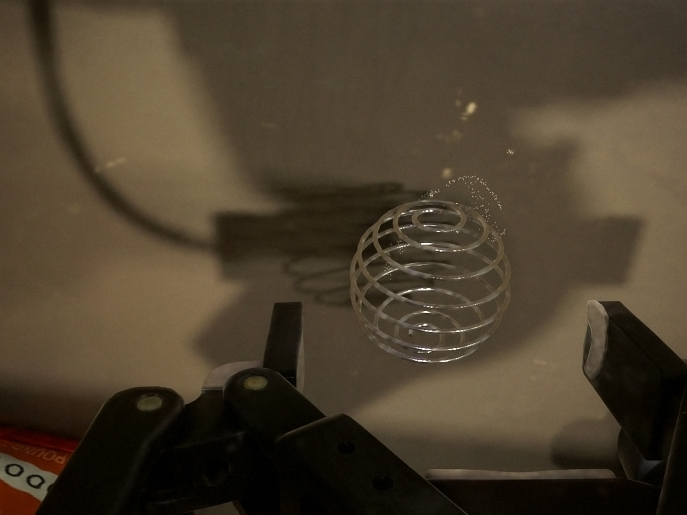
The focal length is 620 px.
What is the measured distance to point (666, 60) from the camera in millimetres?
194

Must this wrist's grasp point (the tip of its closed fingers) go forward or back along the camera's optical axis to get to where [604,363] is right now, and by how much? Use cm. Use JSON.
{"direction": "back", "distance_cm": 2.0}

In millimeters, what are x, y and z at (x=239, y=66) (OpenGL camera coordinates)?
(-33, 61, -198)

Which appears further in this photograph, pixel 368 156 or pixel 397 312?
pixel 397 312

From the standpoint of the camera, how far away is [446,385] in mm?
275

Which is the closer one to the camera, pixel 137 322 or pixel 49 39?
pixel 49 39

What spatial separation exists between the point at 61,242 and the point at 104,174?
0.121 feet

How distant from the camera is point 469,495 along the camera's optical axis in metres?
0.091

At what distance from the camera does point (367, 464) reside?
87 millimetres

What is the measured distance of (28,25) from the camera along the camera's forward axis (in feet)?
0.632

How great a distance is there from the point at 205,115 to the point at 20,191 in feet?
0.251

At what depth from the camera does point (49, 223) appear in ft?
0.763

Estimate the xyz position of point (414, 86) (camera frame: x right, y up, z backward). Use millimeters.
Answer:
(23, 55, -201)

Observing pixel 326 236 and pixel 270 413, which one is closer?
pixel 270 413

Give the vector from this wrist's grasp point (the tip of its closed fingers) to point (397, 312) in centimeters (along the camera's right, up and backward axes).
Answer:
(-0.4, -0.5, -8.1)

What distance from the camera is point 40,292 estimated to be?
251mm

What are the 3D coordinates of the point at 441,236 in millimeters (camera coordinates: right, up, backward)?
(36, 8, -232)

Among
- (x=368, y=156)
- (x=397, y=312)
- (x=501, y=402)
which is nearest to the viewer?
(x=368, y=156)

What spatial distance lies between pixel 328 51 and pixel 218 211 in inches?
2.80

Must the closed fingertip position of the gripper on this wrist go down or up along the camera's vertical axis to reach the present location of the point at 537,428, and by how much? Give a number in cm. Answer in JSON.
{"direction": "down", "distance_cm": 6.3}

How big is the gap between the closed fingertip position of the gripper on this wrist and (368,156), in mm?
70

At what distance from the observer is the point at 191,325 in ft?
0.848

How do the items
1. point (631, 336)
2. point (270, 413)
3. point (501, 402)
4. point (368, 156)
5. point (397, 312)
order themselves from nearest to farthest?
point (270, 413), point (631, 336), point (368, 156), point (397, 312), point (501, 402)

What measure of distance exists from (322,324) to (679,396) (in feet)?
0.504

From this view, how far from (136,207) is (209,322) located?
0.057m

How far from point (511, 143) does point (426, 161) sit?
29 mm

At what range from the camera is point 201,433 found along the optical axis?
110 mm
